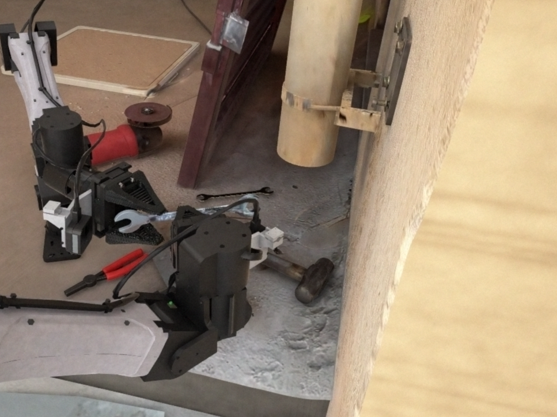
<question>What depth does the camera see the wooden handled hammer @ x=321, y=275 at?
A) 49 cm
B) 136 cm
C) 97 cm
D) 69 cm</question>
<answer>C</answer>
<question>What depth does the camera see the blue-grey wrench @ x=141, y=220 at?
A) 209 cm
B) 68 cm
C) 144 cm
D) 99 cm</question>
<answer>B</answer>
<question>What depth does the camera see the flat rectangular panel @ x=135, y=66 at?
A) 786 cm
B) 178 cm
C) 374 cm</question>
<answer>B</answer>
